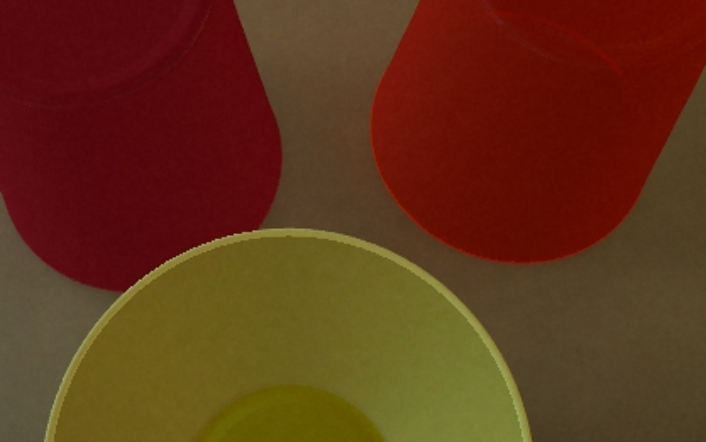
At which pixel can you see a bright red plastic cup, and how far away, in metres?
(507, 36), 0.171 metres

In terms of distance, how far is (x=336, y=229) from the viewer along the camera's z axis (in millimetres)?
242

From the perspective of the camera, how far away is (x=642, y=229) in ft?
0.810

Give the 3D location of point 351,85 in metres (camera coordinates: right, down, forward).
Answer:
(-0.001, -0.038, 0.257)

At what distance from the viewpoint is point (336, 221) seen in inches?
9.55

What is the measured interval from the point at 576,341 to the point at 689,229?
0.045 meters

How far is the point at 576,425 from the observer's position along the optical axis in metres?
0.228

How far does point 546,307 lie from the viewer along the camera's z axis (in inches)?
9.36

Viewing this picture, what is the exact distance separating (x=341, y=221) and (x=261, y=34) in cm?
6.2

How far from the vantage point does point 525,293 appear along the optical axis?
0.783 ft

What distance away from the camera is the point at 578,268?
0.794 ft

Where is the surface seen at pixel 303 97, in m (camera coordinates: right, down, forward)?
(-0.014, -0.035, 0.255)

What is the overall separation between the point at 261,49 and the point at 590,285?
4.37 inches

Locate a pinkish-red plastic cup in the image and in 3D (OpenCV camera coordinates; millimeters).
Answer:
[122,139], at (-44, -16, 171)

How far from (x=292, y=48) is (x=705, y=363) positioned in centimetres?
13.8

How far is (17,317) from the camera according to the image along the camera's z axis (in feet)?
0.748
